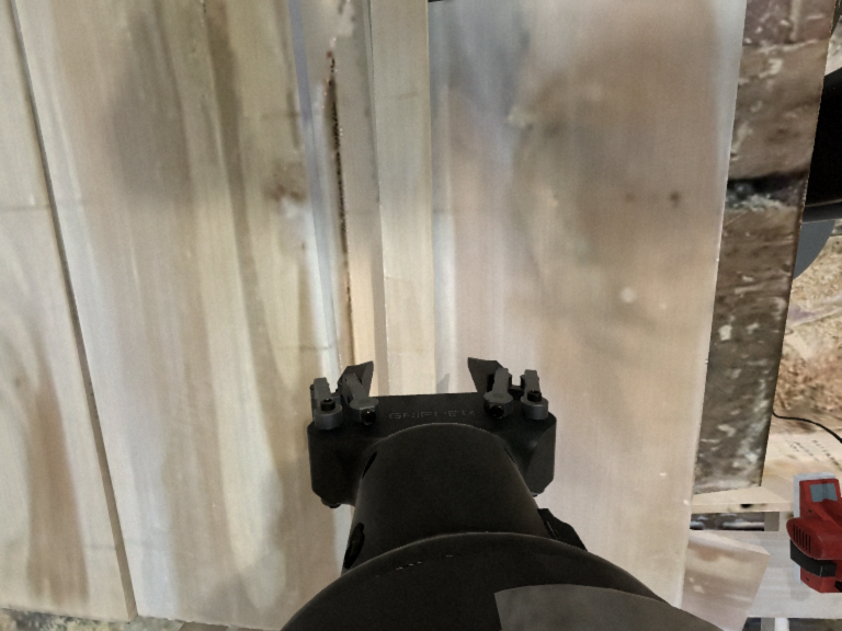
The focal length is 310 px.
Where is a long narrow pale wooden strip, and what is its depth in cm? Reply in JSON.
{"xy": [408, 299], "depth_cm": 22.5}
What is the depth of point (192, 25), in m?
0.219
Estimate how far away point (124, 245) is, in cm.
25.1
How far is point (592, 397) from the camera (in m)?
0.256
